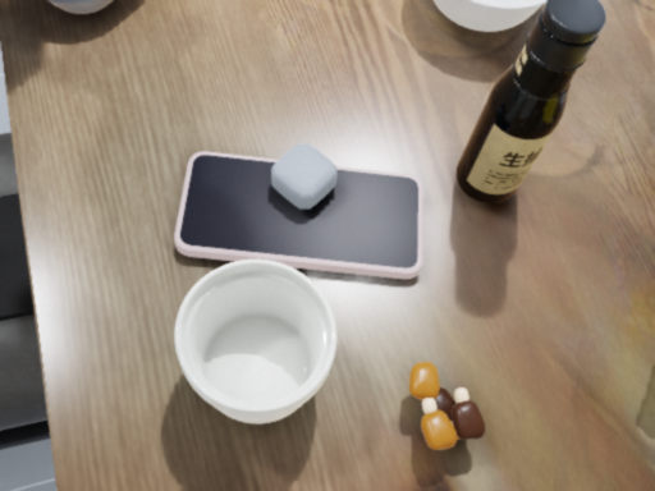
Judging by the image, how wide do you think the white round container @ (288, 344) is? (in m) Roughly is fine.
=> My estimate is 0.09 metres.
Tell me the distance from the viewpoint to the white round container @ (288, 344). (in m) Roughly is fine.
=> Its depth is about 0.42 metres.
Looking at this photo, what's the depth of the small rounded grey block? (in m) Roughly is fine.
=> It's 0.44 metres away.
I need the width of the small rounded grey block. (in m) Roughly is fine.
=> It measures about 0.04 metres.
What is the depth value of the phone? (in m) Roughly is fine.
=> Close to 0.46 metres.
